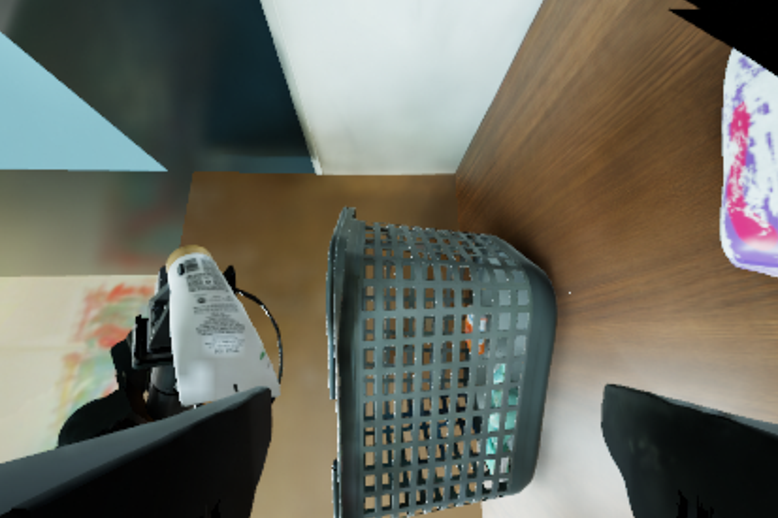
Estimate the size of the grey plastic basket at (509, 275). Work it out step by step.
Actual size ≈ 37.7 cm
Edge pixels: (441, 230), (441, 509)
Size in the image = 509 - 230 = 279 px
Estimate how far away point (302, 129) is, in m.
0.800
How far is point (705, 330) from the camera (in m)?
0.245
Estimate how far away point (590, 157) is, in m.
0.372
